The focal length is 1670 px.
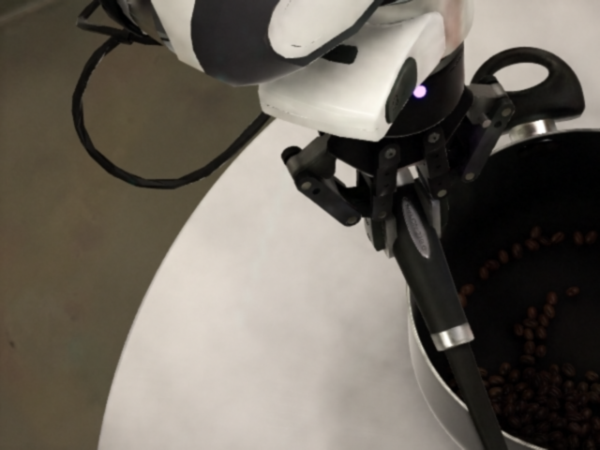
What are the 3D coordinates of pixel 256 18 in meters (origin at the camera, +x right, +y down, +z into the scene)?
(-0.018, -0.085, 0.688)

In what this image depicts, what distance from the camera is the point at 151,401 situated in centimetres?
118.2

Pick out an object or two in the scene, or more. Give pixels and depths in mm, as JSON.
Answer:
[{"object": "dark beans", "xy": [558, 422], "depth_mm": 1139}, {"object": "black spoon", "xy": [437, 295], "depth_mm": 950}]

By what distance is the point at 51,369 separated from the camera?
2020mm

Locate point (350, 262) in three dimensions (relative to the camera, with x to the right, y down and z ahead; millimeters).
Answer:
(37, 28, 1227)

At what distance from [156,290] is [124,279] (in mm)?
857

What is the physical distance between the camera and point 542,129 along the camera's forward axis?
1.153 m

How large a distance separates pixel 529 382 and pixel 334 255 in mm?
175

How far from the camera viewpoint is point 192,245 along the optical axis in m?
1.244

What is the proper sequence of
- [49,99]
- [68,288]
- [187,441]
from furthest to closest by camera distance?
1. [49,99]
2. [68,288]
3. [187,441]

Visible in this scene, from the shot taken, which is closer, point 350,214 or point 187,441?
point 350,214

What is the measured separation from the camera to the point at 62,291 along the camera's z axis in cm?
207.4

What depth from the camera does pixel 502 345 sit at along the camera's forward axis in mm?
1183

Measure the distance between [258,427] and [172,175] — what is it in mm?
1012

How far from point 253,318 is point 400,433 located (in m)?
0.139

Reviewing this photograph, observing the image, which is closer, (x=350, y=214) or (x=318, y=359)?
(x=350, y=214)

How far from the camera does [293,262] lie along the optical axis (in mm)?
1231

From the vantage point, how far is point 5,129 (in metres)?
2.203
